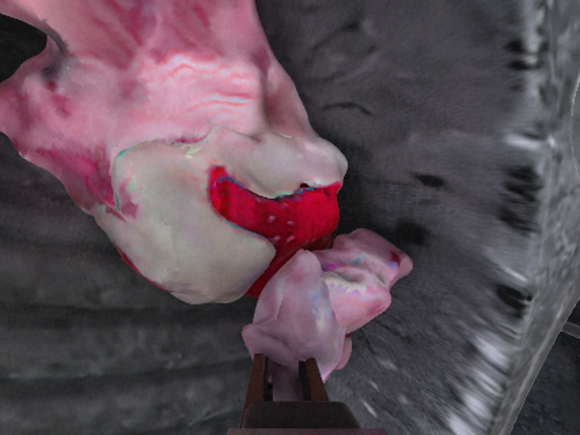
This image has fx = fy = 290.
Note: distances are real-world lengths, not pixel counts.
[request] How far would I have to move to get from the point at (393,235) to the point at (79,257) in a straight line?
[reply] 7.0 in.
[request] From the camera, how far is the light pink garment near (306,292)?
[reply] 5.3 in.
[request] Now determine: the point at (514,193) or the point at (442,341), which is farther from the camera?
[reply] The point at (442,341).
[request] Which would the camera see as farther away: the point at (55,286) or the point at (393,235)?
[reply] The point at (393,235).
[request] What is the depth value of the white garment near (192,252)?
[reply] 4.7 in.
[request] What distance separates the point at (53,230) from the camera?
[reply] 5.4 in.
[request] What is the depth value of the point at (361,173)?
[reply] 7.2 in.
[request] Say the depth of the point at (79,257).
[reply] 5.6 in.
